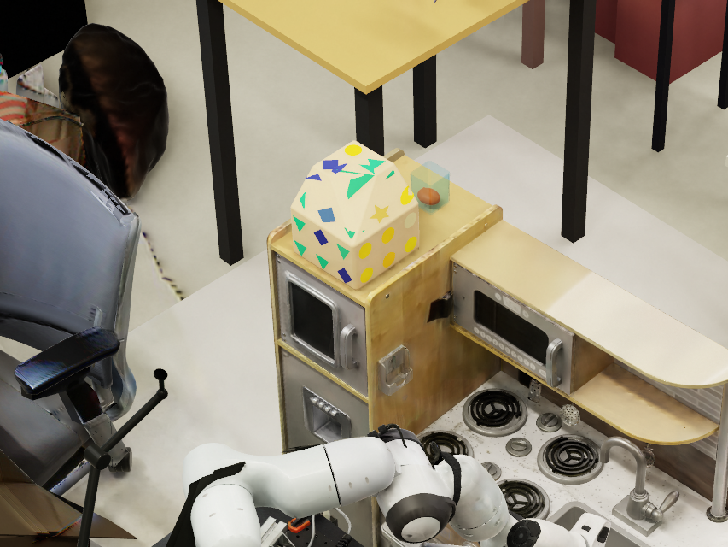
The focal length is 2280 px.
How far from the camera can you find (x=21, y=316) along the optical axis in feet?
16.039

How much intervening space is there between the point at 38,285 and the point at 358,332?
777 millimetres

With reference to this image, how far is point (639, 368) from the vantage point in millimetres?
4229

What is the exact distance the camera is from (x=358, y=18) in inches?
204.83

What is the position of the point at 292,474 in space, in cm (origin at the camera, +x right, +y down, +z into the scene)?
(-12.0, 33.7, 382.2)

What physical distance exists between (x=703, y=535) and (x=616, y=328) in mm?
480

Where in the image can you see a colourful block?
(364,238)

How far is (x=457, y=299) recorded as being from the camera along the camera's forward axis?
14.901ft

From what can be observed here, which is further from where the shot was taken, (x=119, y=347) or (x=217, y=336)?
(x=217, y=336)

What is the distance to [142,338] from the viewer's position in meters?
5.784

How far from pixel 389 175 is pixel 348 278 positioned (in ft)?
0.694

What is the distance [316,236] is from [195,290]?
5.185 ft

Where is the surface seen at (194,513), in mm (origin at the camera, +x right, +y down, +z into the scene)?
(-284, 401, 3818)

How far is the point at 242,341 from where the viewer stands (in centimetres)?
576.4

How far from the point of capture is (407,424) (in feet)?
15.278

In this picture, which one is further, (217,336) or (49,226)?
(217,336)

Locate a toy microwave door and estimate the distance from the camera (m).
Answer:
(472, 313), 4.529 m

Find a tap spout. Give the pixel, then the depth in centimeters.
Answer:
[637,450], 440.1 centimeters

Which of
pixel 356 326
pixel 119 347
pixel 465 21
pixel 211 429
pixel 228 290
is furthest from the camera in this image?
pixel 228 290

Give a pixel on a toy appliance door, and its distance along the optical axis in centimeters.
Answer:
(305, 315), 453.6 centimeters

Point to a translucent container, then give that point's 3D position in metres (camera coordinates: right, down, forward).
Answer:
[429,191], at (0.130, -0.163, 4.505)

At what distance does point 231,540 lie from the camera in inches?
147.64
